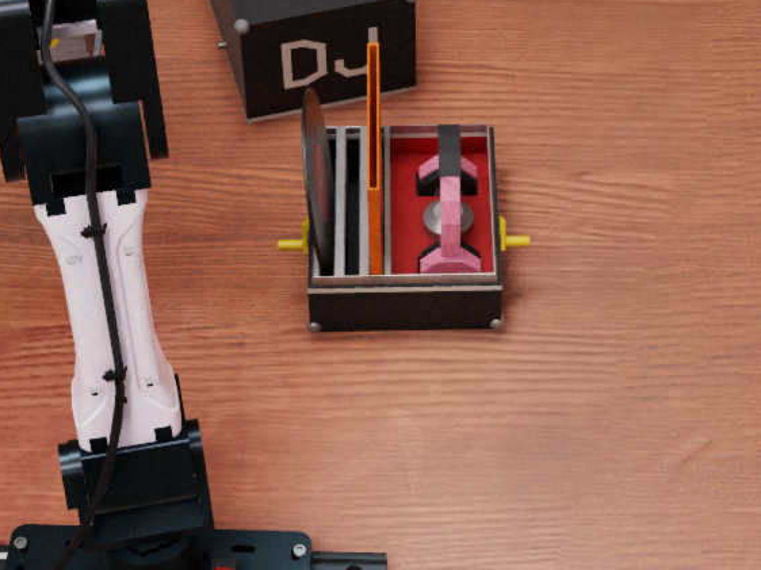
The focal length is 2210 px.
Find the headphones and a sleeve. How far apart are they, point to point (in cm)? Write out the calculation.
Headphones: at (458, 259), depth: about 161.0 cm
Sleeve: at (378, 270), depth: about 158.2 cm
Offset in the image plane: about 5.7 cm
Depth offset = 161.0 - 158.2 = 2.8 cm
Straight-line distance = sqrt(offset in the image plane^2 + depth offset^2) = sqrt(5.7^2 + 2.8^2) = 6.4 cm
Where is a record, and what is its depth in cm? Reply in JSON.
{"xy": [320, 144], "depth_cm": 163.8}
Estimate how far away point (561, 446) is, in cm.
155.7
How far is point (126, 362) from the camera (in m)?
1.30
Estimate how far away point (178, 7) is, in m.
1.86
